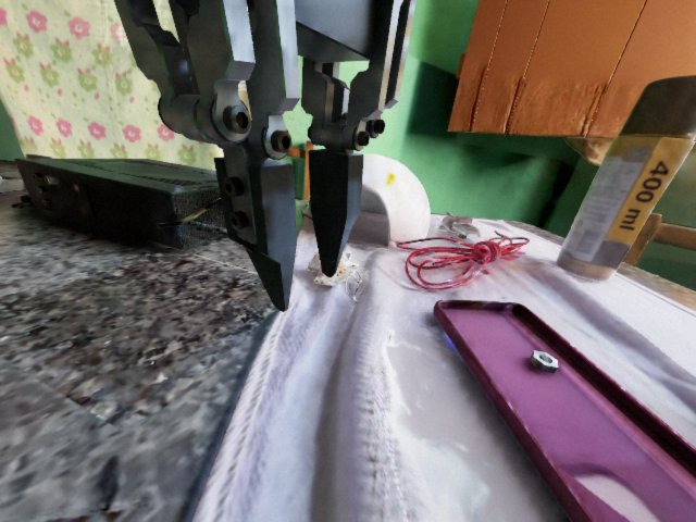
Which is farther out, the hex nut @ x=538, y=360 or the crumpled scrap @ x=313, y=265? The crumpled scrap
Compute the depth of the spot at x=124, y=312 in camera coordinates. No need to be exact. Roughly 0.18 metres
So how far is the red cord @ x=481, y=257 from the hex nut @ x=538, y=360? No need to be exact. Roughly 0.16 metres
